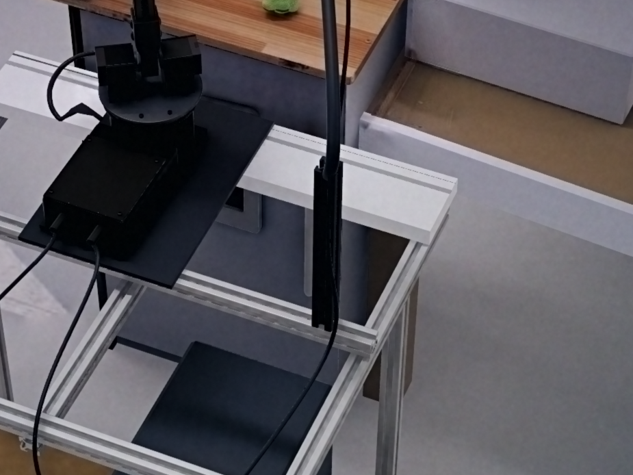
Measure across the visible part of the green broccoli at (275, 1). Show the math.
True span ≈ 3.9 cm
Endpoints: (262, 0), (297, 3)
Apparent span = √((297 − 262)² + (3 − 0)²) = 35 px
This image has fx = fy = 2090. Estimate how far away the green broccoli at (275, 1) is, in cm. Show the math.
Depth = focal length × true span ÷ apparent span = 2090 × 3.9 ÷ 35 = 232.9 cm
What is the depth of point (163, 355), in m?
2.754
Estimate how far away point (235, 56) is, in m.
2.292
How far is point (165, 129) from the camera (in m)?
2.051
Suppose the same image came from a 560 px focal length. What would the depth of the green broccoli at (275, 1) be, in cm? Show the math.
Depth = focal length × true span ÷ apparent span = 560 × 3.9 ÷ 35 = 62.4 cm
